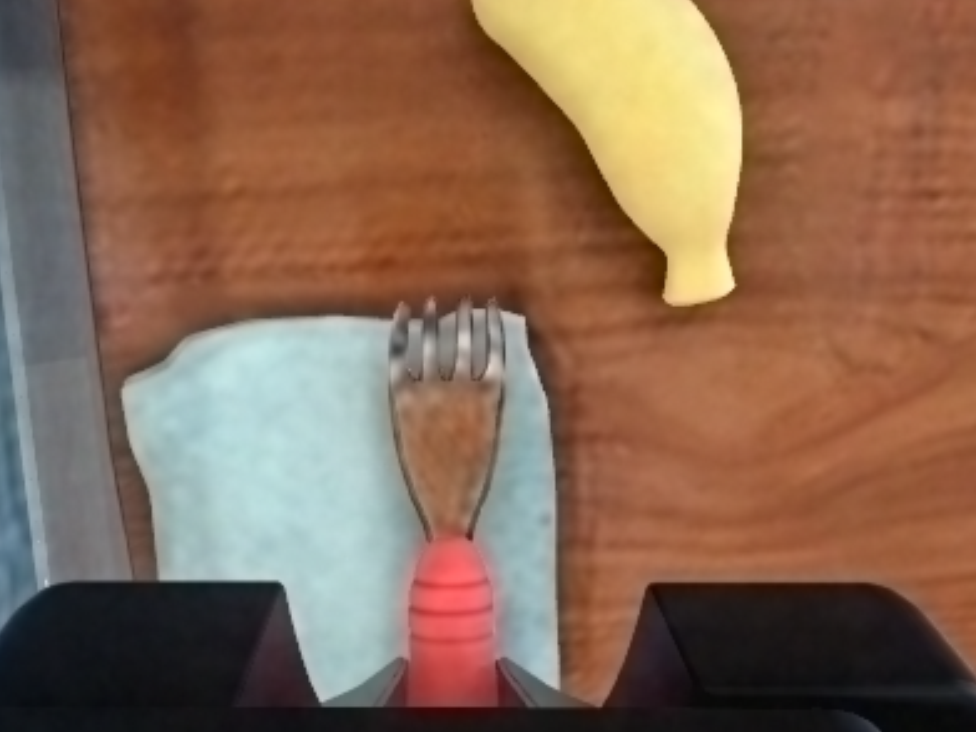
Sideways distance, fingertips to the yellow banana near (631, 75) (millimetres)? right 38 mm
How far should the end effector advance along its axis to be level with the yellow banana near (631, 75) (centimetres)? 4.6 cm
